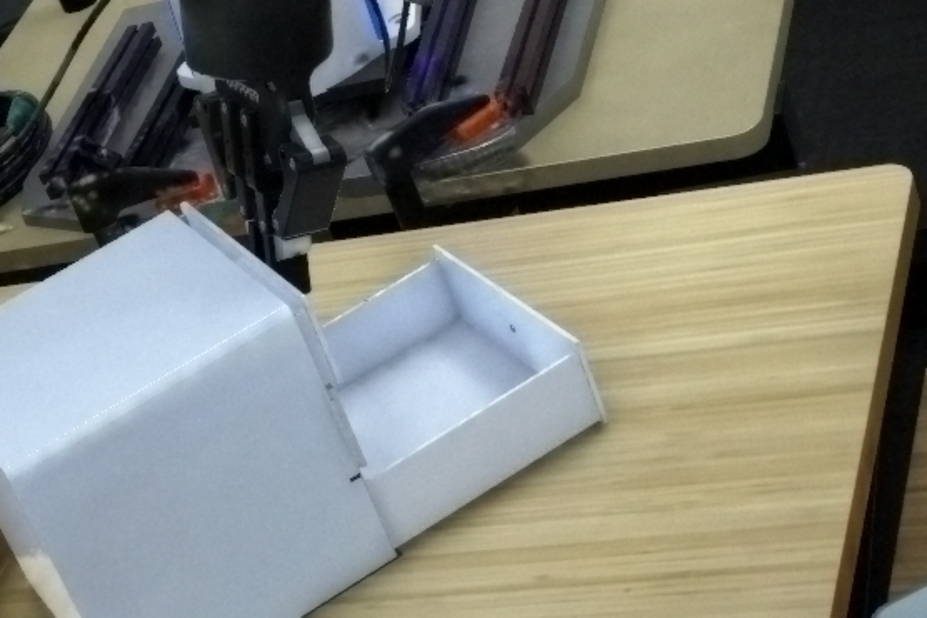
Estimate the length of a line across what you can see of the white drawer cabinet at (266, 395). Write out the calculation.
Physical size ≈ 22.3 cm
Opposite edges: (162, 213), (369, 576)
Apparent size = √((369 − 162)² + (576 − 213)²) = 418 px
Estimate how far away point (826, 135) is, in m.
3.101
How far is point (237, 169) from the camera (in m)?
1.257
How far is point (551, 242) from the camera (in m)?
1.487
